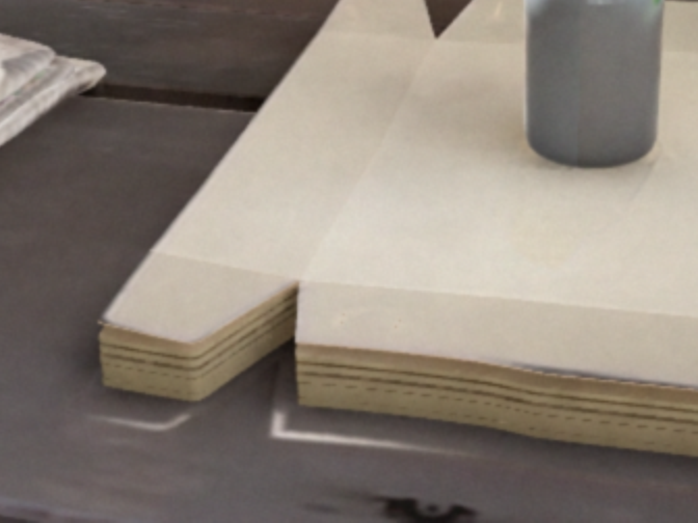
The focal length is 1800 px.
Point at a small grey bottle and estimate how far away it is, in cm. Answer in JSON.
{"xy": [601, 57], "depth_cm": 50.6}
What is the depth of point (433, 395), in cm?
41.7
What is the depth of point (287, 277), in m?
0.457
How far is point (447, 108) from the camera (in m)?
0.570
